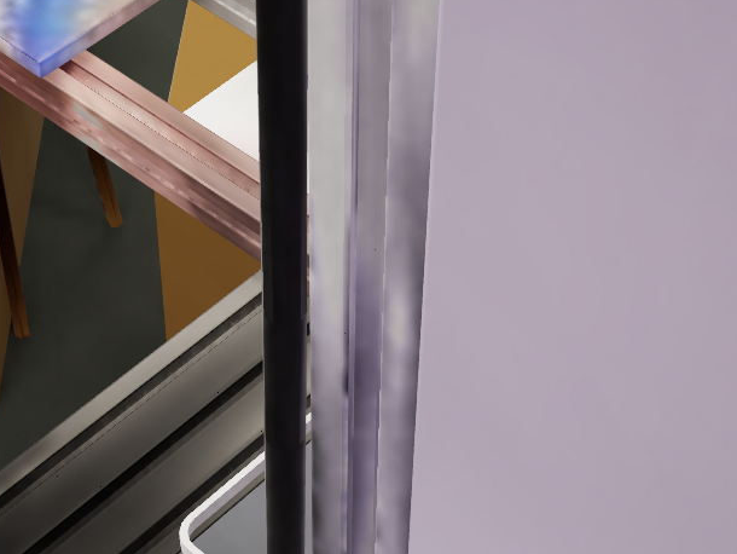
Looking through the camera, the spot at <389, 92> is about 0.328 meters away.
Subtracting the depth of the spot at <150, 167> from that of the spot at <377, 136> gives -0.641 meters.
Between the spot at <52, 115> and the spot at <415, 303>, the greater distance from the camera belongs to the spot at <52, 115>.
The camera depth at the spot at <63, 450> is 0.892 meters.
